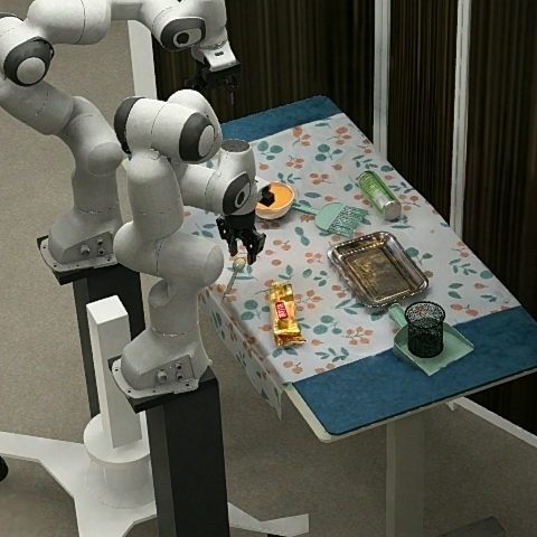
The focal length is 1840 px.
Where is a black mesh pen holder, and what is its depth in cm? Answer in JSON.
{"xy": [425, 348], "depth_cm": 422.2}
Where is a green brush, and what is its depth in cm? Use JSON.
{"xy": [329, 213], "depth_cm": 465.7}
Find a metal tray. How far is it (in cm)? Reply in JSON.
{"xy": [382, 264], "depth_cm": 450.6}
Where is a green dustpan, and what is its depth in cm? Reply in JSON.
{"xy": [454, 342], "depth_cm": 427.4}
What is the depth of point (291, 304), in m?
4.356
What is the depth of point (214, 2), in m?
4.284
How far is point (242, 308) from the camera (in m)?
4.421
